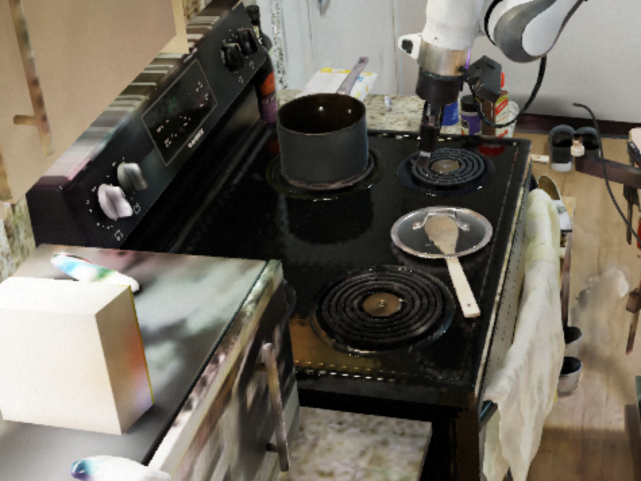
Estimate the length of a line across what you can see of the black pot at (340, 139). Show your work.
True size ≈ 18.0 cm
Endpoints: (275, 120), (365, 120)
Apparent size = 365 − 275 = 90 px
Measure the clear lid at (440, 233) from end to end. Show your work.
True size ≈ 17.6 cm
Endpoints: (391, 233), (492, 233)
Apparent size = 492 − 391 = 101 px
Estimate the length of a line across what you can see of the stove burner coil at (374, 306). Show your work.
True size ≈ 18.9 cm
Endpoints: (324, 306), (442, 306)
Apparent size = 442 − 324 = 118 px
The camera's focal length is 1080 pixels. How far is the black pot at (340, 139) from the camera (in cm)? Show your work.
Distance = focal length × true size / apparent size = 1080 × 18.0 / 90 = 216.0 cm
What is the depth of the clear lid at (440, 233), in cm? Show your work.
Distance = focal length × true size / apparent size = 1080 × 17.6 / 101 = 188.2 cm
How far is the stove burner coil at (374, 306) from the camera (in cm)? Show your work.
Distance = focal length × true size / apparent size = 1080 × 18.9 / 118 = 173.0 cm
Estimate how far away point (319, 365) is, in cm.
160.7
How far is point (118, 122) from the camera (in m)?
1.721
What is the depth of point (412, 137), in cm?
223.0
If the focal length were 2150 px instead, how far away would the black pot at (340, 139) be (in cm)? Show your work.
Distance = focal length × true size / apparent size = 2150 × 18.0 / 90 = 430.0 cm
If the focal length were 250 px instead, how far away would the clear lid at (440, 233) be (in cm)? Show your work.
Distance = focal length × true size / apparent size = 250 × 17.6 / 101 = 43.6 cm
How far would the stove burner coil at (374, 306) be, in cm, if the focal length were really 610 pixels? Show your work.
Distance = focal length × true size / apparent size = 610 × 18.9 / 118 = 97.7 cm
